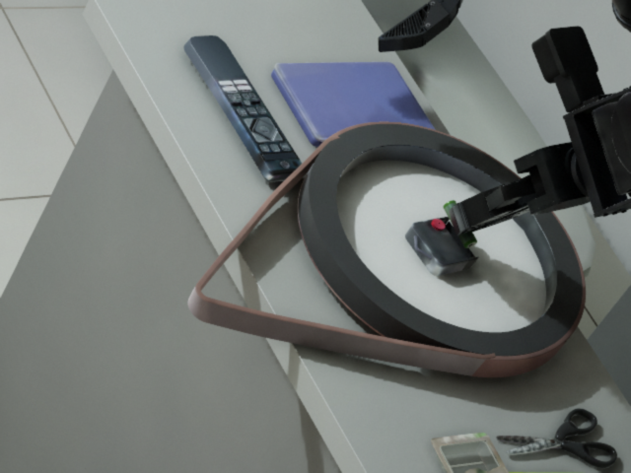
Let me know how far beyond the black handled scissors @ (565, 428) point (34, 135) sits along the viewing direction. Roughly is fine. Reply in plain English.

The offset in depth of point (34, 135) relative to the black handled scissors @ (565, 428) is 1.6 metres.

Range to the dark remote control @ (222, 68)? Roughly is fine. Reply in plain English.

Measured from the camera, the dark remote control @ (222, 68) is 2.1 metres away.

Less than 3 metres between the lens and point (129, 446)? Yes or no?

yes

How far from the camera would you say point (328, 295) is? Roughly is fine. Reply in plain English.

From the viewpoint of this photo, point (328, 295) is 1.9 metres away.

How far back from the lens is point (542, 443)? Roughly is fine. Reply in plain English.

The range from the camera to point (542, 443) is 1.9 metres.

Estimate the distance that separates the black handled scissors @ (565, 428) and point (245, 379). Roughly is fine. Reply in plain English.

The black handled scissors @ (565, 428) and point (245, 379) sit about 0.3 metres from each other.

